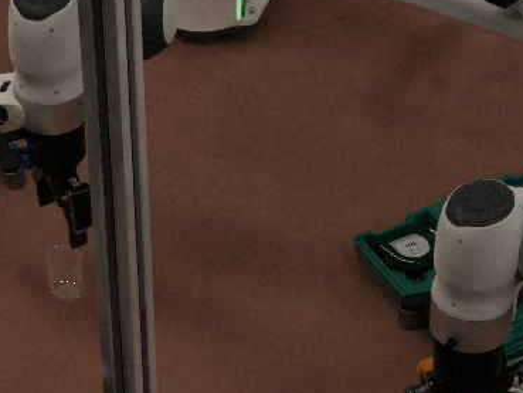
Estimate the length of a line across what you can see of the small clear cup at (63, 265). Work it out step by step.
True size ~ 7.4 cm
Edges: (61, 301), (65, 244)
Size in the image = sqrt((65 - 61)**2 + (301 - 244)**2) = 57 px
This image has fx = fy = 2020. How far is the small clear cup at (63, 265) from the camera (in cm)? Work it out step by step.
Depth = focal length * true size / size in the image = 2020 * 7.4 / 57 = 262.2 cm
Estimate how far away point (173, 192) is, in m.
2.778
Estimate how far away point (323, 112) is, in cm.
290.9
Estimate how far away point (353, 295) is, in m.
2.629
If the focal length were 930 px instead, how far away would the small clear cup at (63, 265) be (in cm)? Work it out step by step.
Depth = focal length * true size / size in the image = 930 * 7.4 / 57 = 120.7 cm
